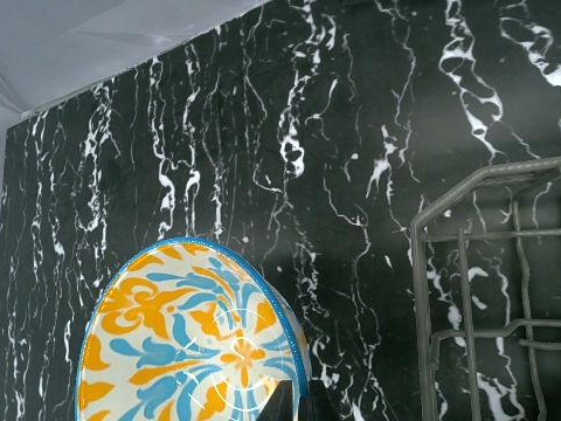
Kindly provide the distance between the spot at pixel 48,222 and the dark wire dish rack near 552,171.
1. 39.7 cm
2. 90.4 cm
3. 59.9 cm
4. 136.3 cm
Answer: 3. 59.9 cm
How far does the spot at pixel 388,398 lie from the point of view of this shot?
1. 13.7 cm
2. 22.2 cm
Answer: 2. 22.2 cm
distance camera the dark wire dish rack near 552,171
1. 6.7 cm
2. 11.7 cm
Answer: 2. 11.7 cm
